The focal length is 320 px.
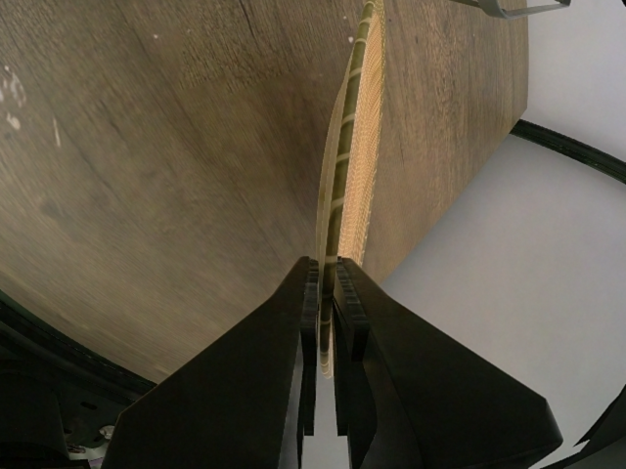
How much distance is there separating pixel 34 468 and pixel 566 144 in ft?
2.608

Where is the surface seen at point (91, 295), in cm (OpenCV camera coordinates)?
(-13.7, 3.8, 16.4)

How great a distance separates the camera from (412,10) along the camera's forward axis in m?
0.223

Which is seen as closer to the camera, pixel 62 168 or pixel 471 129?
pixel 62 168

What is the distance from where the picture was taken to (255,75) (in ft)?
0.571

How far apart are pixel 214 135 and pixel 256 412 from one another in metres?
0.173

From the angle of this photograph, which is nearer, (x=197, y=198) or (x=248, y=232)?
(x=197, y=198)

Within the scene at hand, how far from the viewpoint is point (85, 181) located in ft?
0.452

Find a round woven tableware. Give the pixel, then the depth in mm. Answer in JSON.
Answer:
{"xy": [345, 125], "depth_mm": 67}

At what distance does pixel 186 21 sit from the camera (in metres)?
0.133

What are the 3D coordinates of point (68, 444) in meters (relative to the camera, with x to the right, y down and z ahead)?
(-0.174, 0.150, 0.148)

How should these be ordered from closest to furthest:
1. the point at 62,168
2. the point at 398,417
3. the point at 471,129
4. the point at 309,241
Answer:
the point at 398,417 < the point at 62,168 < the point at 309,241 < the point at 471,129

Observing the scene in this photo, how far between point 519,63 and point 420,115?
32.3cm

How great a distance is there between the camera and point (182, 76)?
0.484 ft

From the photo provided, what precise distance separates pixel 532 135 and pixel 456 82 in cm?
36.5

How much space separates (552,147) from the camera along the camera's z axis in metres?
0.501

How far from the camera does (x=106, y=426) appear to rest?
194 millimetres

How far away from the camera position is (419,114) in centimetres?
29.2
